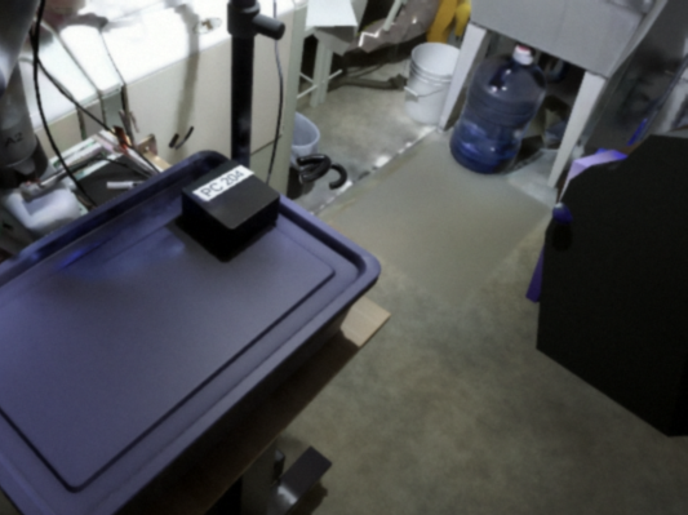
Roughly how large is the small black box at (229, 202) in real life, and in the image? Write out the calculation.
Physical size ≈ 13.0 cm
Edges: (198, 178), (262, 229)
Size in the image = √((262 - 198)² + (229 - 178)²) = 82 px
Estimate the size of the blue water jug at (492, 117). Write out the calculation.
Physical size ≈ 51.2 cm
Edges: (468, 169), (527, 45)
Size in the image = √((527 - 468)² + (169 - 45)²) = 137 px
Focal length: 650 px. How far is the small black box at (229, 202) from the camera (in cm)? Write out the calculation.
Depth = focal length · physical size / size in the image = 650 · 13.0 / 82 = 103.0 cm
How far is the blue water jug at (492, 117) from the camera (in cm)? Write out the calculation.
Depth = focal length · physical size / size in the image = 650 · 51.2 / 137 = 242.9 cm
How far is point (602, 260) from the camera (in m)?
1.73
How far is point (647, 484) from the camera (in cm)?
179.1
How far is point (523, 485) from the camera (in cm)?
176.2
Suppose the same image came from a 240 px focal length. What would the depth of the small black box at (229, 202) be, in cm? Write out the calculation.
Depth = focal length · physical size / size in the image = 240 · 13.0 / 82 = 38.0 cm
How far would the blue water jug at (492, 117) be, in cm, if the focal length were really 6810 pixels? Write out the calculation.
Depth = focal length · physical size / size in the image = 6810 · 51.2 / 137 = 2545.1 cm
